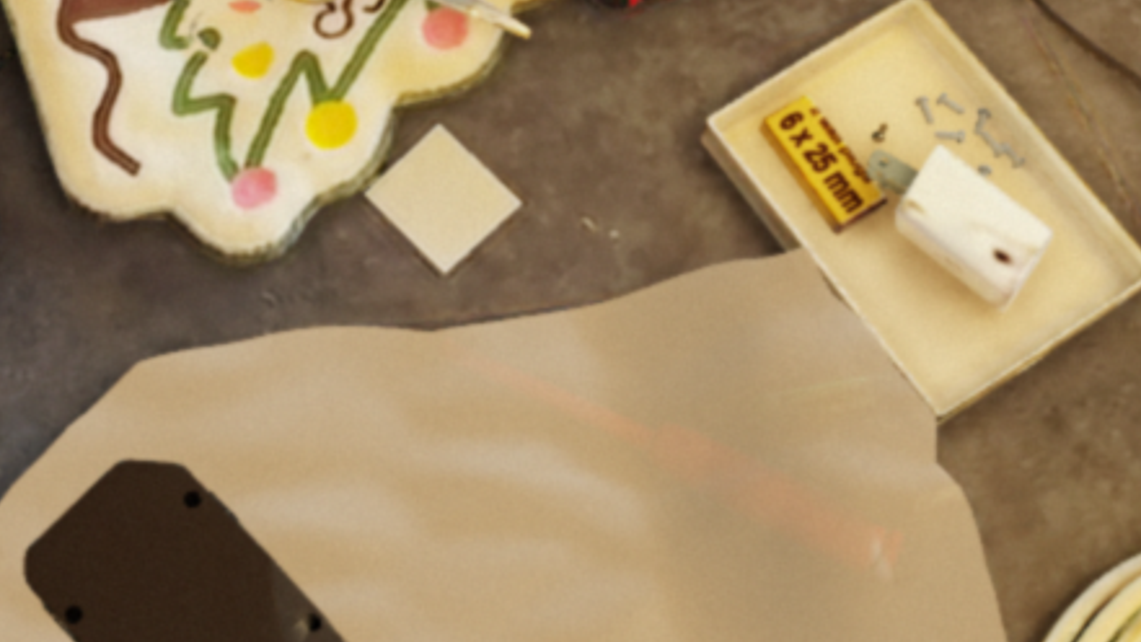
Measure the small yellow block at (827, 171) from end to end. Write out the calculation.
Actual size ≈ 4.2 cm
Endpoints: (780, 108), (863, 219)
Size in the image = sqrt((863 - 780)^2 + (219 - 108)^2) = 139 px
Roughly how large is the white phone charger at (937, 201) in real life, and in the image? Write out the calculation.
Actual size ≈ 5.5 cm
Endpoints: (874, 152), (1029, 272)
Size in the image = sqrt((1029 - 874)^2 + (272 - 152)^2) = 196 px
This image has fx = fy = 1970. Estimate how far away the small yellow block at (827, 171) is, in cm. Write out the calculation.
Distance from the camera = focal length * actual size / size in the image = 1970 * 4.2 / 139 = 59.5 cm
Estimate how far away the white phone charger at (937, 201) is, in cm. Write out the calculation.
Distance from the camera = focal length * actual size / size in the image = 1970 * 5.5 / 196 = 55.3 cm
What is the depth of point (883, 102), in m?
0.608
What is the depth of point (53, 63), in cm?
60.4
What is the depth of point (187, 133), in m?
0.602
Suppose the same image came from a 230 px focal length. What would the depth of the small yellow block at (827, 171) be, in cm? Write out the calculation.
Distance from the camera = focal length * actual size / size in the image = 230 * 4.2 / 139 = 6.9 cm
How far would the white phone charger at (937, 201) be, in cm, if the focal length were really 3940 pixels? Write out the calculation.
Distance from the camera = focal length * actual size / size in the image = 3940 * 5.5 / 196 = 110.6 cm
